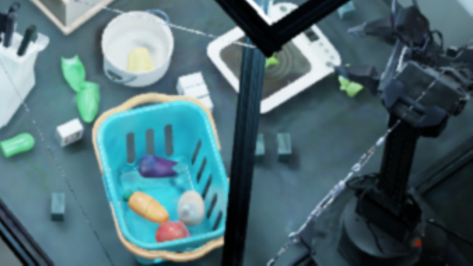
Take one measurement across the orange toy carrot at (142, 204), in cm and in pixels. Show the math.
True size: about 8.1 cm
Edge pixels: (124, 193), (167, 219)
Apparent size = sqrt((167 - 124)^2 + (219 - 193)^2) = 50 px
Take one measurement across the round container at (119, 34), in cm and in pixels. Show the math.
True size: about 12.4 cm
Edge pixels: (137, 11), (137, 86)
Apparent size = 86 - 11 = 75 px
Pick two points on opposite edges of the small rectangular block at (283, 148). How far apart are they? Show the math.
True size: about 4.5 cm
Edge pixels: (283, 133), (283, 162)
Apparent size = 162 - 133 = 29 px
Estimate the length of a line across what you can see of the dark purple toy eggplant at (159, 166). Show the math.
True size: about 6.7 cm
Edge pixels: (138, 166), (181, 166)
Apparent size = 181 - 138 = 43 px
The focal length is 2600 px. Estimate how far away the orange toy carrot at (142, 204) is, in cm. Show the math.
Distance = focal length * true size / apparent size = 2600 * 8.1 / 50 = 421.2 cm
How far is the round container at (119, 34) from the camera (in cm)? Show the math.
Distance = focal length * true size / apparent size = 2600 * 12.4 / 75 = 429.9 cm
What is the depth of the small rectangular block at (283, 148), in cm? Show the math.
Distance = focal length * true size / apparent size = 2600 * 4.5 / 29 = 403.4 cm
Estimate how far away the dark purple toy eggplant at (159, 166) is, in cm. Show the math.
Distance = focal length * true size / apparent size = 2600 * 6.7 / 43 = 405.1 cm
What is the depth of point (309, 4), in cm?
275.6
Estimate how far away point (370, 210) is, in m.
3.920
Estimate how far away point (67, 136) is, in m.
4.098
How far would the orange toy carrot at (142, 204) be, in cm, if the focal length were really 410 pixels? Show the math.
Distance = focal length * true size / apparent size = 410 * 8.1 / 50 = 66.4 cm
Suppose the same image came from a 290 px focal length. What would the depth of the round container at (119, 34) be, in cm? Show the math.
Distance = focal length * true size / apparent size = 290 * 12.4 / 75 = 47.9 cm
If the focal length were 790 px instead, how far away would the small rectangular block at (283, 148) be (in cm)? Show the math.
Distance = focal length * true size / apparent size = 790 * 4.5 / 29 = 122.6 cm
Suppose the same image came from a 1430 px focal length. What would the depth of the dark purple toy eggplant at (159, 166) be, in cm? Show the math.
Distance = focal length * true size / apparent size = 1430 * 6.7 / 43 = 222.8 cm
